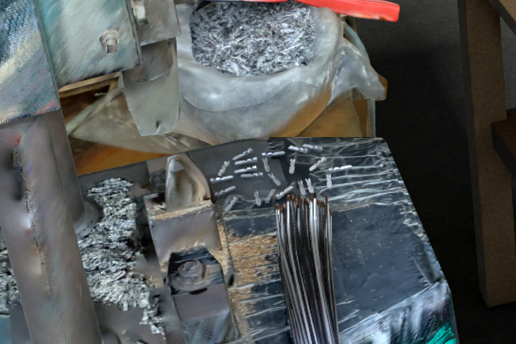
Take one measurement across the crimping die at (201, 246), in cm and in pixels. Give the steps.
Physical size ≈ 5.0 cm
Endpoints: (157, 257), (227, 240)
Apparent size = √((227 − 157)² + (257 − 240)²) = 72 px
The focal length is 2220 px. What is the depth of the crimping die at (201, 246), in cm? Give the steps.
Distance = focal length × physical size / apparent size = 2220 × 5.0 / 72 = 154.2 cm
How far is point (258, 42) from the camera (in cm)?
179.1
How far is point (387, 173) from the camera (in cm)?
159.3
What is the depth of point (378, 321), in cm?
143.9
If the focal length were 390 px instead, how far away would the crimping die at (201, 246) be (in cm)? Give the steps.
Distance = focal length × physical size / apparent size = 390 × 5.0 / 72 = 27.1 cm
